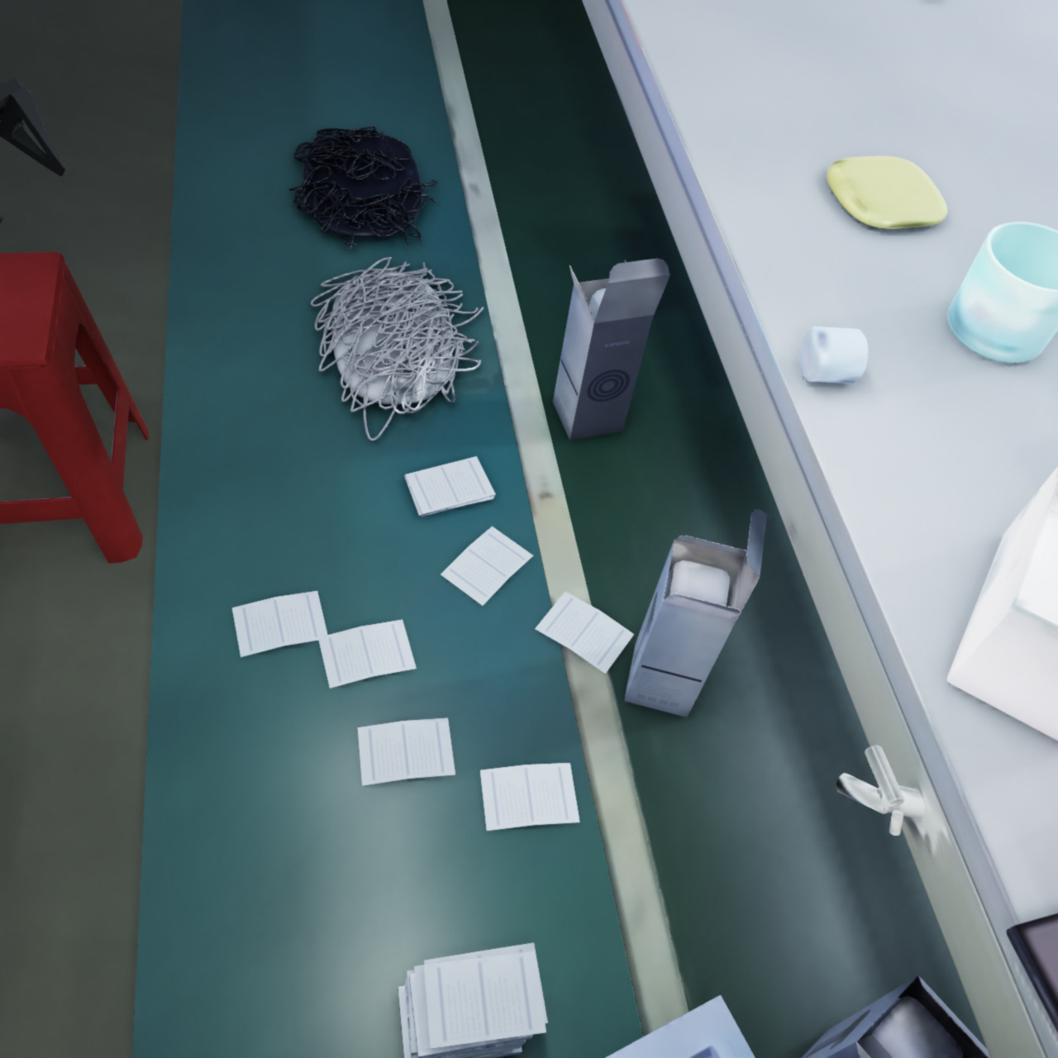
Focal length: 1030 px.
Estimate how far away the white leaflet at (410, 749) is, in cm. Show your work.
Real size ≈ 8.4 cm
Opposite edges: (359, 756), (451, 745)
Apparent size = √((451 - 359)² + (756 - 745)²) = 93 px
Distance = focal length × real size / apparent size = 1030 × 8.4 / 93 = 93.0 cm
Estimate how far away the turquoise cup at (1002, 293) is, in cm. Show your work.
Real size ≈ 8.0 cm
Opposite edges: (1002, 224), (1002, 361)
Apparent size = 361 - 224 = 137 px
Distance = focal length × real size / apparent size = 1030 × 8.0 / 137 = 60.1 cm
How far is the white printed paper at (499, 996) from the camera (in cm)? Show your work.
Real size ≈ 8.4 cm
Opposite edges: (427, 1006), (540, 991)
Apparent size = √((540 - 427)² + (1006 - 991)²) = 114 px
Distance = focal length × real size / apparent size = 1030 × 8.4 / 114 = 75.9 cm
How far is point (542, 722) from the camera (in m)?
0.983
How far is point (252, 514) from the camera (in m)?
1.091
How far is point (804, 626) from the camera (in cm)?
108.2
